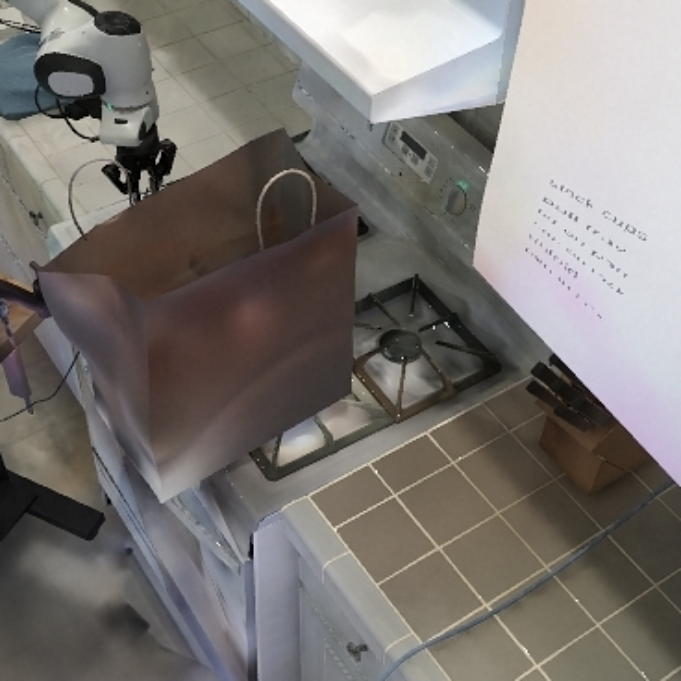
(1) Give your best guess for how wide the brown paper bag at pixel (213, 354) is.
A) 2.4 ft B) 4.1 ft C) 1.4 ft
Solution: C
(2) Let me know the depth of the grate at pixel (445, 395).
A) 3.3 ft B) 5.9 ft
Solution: B
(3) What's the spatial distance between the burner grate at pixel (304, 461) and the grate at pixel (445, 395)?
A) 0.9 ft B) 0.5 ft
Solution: A
